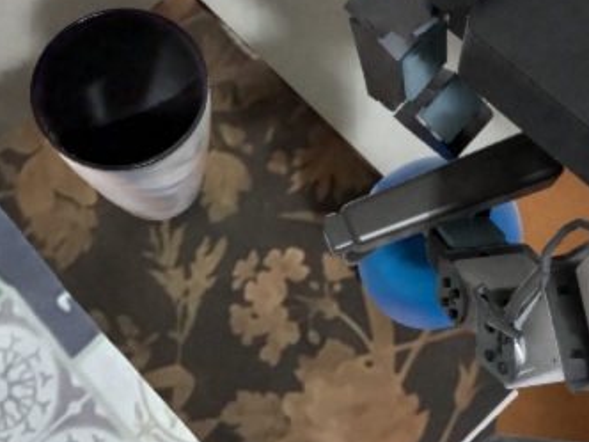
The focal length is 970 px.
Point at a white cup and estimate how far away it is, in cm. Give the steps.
Position in the image: (125, 109)
Opposite edges: (120, 7), (120, 207)
Apparent size = 207 - 7 = 200 px
Real size ≈ 11.0 cm
Depth = focal length × real size / apparent size = 970 × 11.0 / 200 = 53.4 cm
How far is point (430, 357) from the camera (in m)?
0.584
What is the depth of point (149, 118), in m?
0.599
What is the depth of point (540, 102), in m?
0.264
